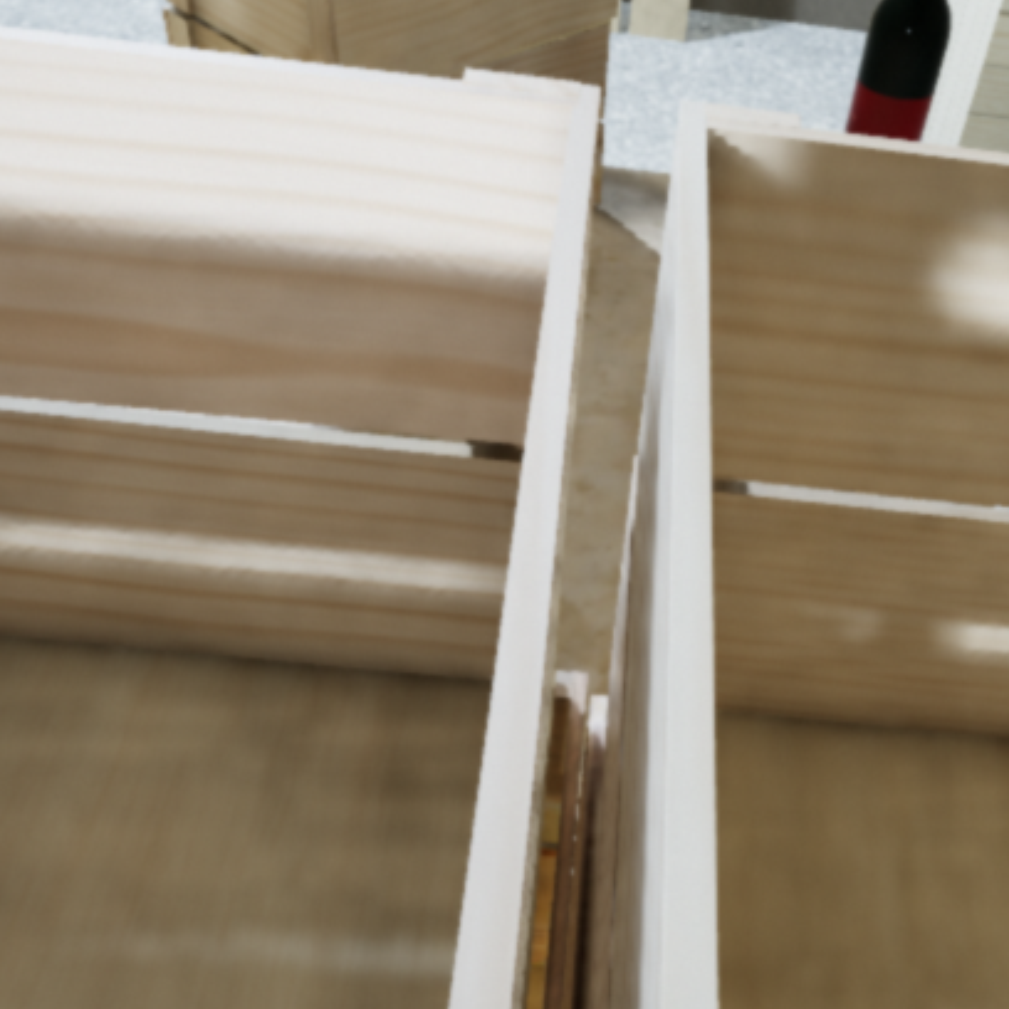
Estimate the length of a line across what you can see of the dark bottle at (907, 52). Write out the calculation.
True span ≈ 7.2 cm
Endpoints: (865, 42), (944, 61)
Span in the image = √((944 - 865)² + (61 - 42)²) = 81 px
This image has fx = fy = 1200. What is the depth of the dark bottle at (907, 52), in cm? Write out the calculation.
Distance from the camera = focal length × true span / span in the image = 1200 × 7.2 / 81 = 106.7 cm
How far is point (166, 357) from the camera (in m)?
0.36
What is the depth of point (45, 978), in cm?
37.2
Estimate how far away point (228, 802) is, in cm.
42.0
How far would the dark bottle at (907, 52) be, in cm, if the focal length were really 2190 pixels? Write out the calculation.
Distance from the camera = focal length × true span / span in the image = 2190 × 7.2 / 81 = 194.7 cm
